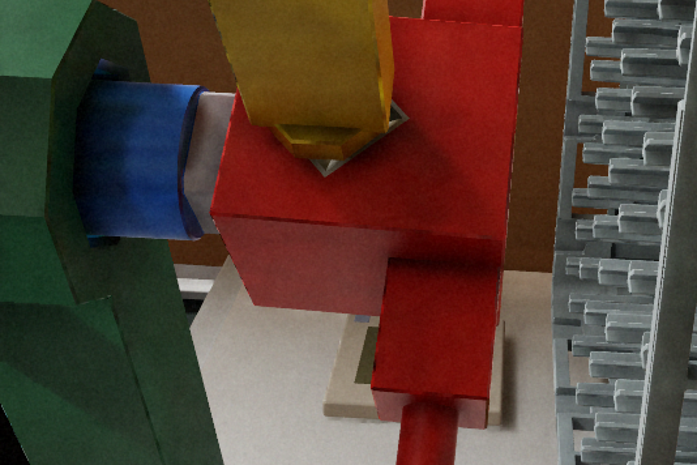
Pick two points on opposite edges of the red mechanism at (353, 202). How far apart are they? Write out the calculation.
Real span ~ 3.0 cm
Endpoints: (214, 190), (508, 216)
Span in pixels = sqrt((508 - 214)**2 + (216 - 190)**2) = 295 px
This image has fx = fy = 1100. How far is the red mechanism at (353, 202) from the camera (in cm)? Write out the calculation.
Depth = focal length * real span / span in pixels = 1100 * 3.0 / 295 = 11.2 cm
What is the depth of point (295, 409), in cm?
77.8
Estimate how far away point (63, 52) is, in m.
0.12
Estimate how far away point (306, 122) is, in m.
0.11
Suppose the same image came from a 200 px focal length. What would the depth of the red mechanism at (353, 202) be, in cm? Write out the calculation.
Depth = focal length * real span / span in pixels = 200 * 3.0 / 295 = 2.0 cm
